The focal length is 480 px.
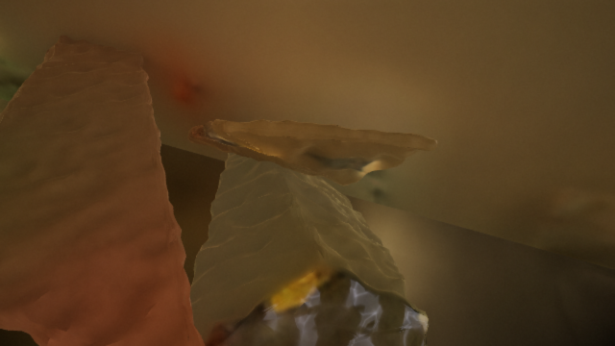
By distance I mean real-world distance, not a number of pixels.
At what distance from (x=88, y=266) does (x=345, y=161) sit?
0.19 m

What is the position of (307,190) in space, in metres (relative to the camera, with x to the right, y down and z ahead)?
(0.000, 0.013, 0.341)

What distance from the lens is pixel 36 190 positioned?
0.770ft

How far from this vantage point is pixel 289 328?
0.22 metres

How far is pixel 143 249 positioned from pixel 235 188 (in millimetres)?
144

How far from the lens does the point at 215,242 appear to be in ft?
0.96

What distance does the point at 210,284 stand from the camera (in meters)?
0.25

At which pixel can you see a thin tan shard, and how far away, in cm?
(307, 149), 32.3 cm

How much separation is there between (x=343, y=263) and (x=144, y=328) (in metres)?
0.11

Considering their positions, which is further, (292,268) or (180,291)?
(292,268)

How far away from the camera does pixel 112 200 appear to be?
0.760ft

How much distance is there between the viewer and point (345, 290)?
233mm

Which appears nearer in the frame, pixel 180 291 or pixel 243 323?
pixel 180 291

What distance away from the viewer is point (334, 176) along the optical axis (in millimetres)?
362

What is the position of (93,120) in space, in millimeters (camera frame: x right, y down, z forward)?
(-134, -33, 299)

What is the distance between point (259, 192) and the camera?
334 mm

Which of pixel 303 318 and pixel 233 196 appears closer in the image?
pixel 303 318

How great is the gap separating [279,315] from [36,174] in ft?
0.47
